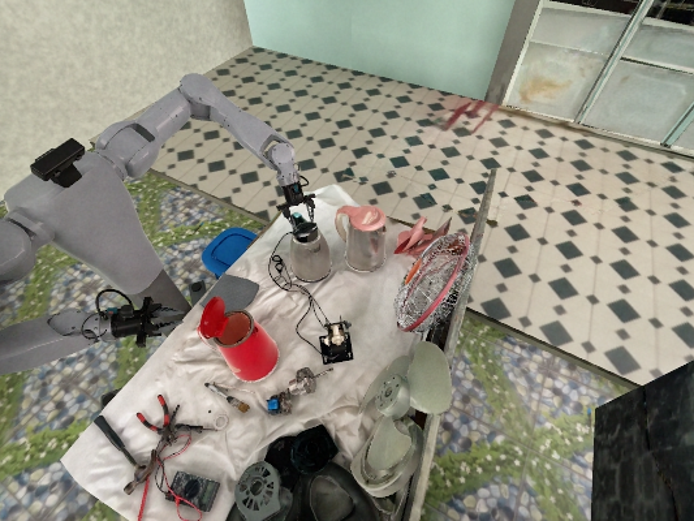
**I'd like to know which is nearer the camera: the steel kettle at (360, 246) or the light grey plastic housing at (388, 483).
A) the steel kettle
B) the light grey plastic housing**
B) the light grey plastic housing

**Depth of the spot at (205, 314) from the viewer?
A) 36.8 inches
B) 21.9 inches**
A) 36.8 inches

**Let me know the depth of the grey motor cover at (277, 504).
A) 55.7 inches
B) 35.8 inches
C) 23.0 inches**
B) 35.8 inches

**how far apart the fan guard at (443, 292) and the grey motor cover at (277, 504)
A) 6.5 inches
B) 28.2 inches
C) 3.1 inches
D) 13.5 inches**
B) 28.2 inches

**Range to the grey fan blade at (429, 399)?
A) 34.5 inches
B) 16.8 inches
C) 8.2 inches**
A) 34.5 inches

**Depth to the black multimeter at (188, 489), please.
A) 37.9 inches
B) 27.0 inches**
A) 37.9 inches

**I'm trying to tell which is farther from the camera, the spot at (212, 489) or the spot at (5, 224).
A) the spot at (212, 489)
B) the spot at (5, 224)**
A) the spot at (212, 489)

